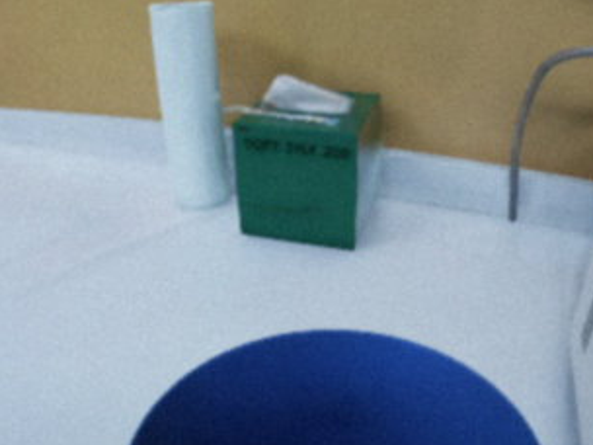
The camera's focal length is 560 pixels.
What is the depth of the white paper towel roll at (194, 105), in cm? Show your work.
Physical size ≈ 6.2 cm
Edge pixels: (160, 109), (220, 103)
Size in the image = √((220 − 160)² + (109 − 103)²) = 60 px
Depth = focal length × physical size / size in the image = 560 × 6.2 / 60 = 57.9 cm
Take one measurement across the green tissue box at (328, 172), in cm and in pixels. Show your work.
Physical size ≈ 14.4 cm
Edge pixels: (236, 182), (380, 167)
Size in the image = √((380 − 236)² + (182 − 167)²) = 145 px
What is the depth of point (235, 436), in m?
0.141
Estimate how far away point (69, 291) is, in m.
0.452
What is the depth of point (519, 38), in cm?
50.3
